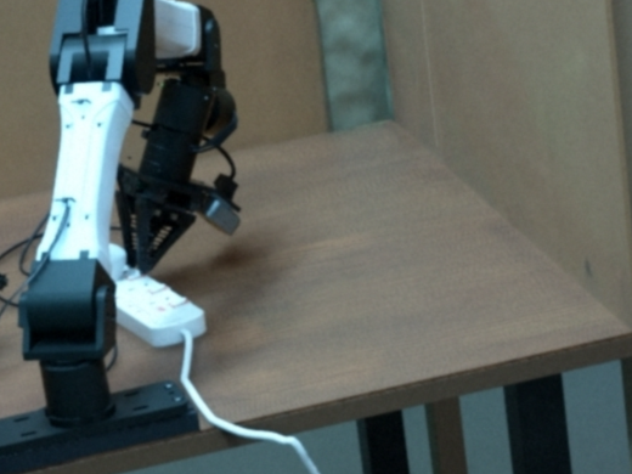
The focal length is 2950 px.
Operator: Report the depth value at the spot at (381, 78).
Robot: 3.64 meters
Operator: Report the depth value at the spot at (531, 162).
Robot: 3.13 meters
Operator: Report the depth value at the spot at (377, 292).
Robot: 3.11 meters
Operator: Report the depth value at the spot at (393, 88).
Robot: 3.62 meters
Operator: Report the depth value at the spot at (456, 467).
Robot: 3.85 meters
